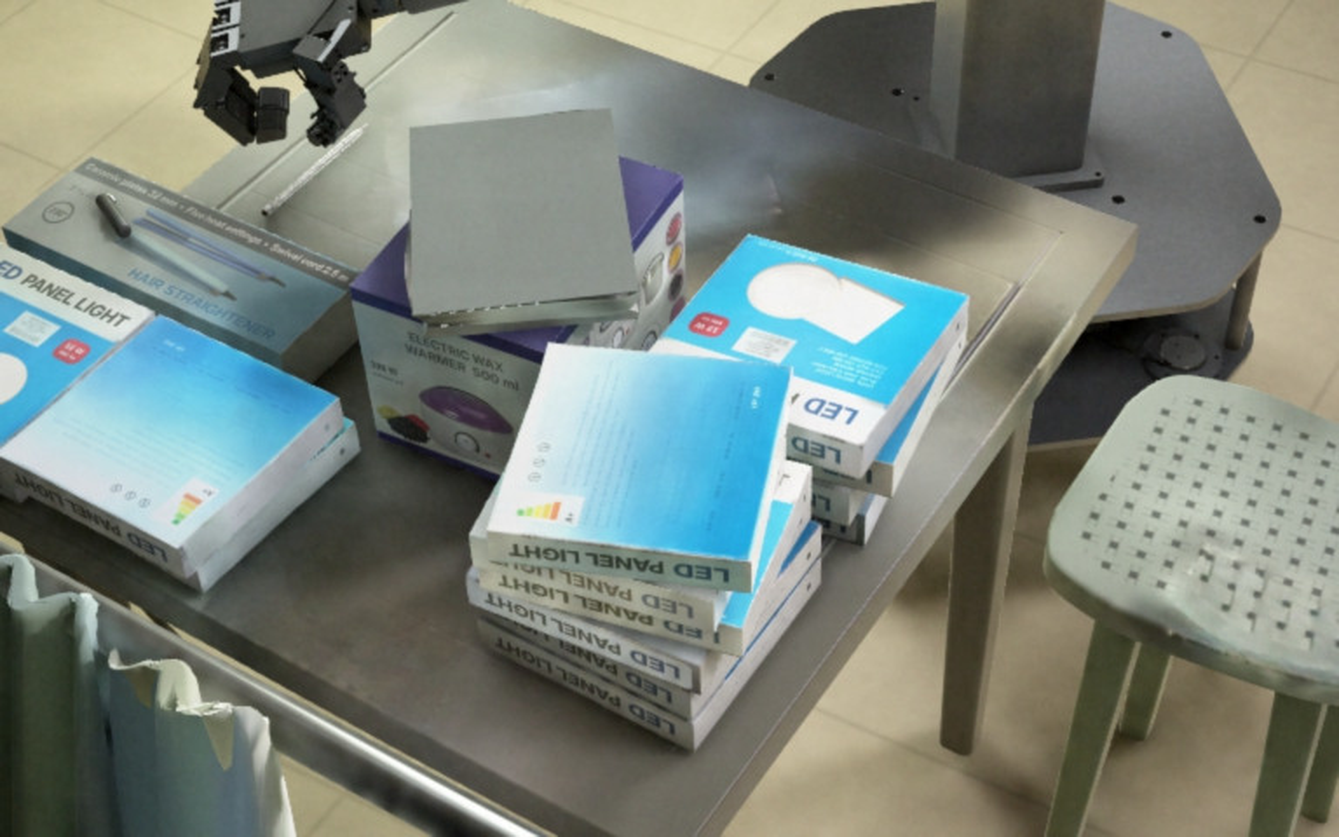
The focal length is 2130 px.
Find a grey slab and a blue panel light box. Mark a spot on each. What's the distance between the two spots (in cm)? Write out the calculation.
Grey slab: at (518, 203), depth ≈ 153.3 cm
Blue panel light box: at (227, 449), depth ≈ 153.3 cm
Offset in the image plane ≈ 27.4 cm
Depth offset = 153.3 − 153.3 = 0.0 cm
Distance = √(offset in the image plane² + depth offset²) = √(27.4² + 0.0²) = 27.4 cm
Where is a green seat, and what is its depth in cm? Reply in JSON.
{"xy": [1235, 513], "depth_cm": 182.5}
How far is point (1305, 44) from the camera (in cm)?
307.9
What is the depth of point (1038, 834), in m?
2.168
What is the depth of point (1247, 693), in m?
2.282
